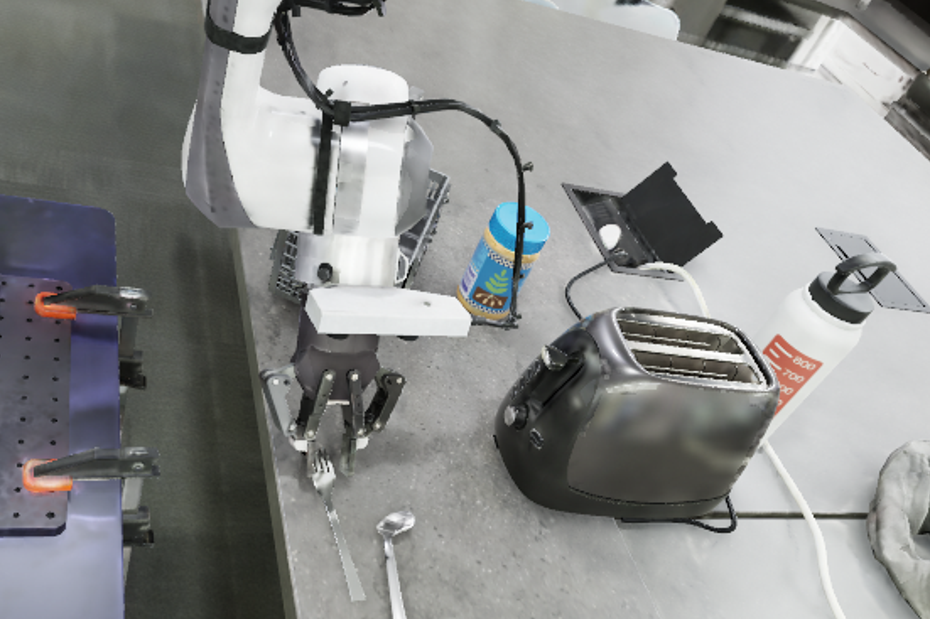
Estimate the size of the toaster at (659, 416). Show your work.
Actual span ≈ 26.9 cm
Edges: (503, 399), (767, 428)
Span in the image = √((767 - 503)² + (428 - 399)²) = 266 px
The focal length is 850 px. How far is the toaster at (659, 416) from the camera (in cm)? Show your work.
Distance from the camera = focal length × actual span / span in the image = 850 × 26.9 / 266 = 86.0 cm
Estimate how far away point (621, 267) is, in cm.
128.5
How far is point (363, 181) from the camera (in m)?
0.60
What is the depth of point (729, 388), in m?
0.83
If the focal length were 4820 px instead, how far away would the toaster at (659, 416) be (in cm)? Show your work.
Distance from the camera = focal length × actual span / span in the image = 4820 × 26.9 / 266 = 487.4 cm
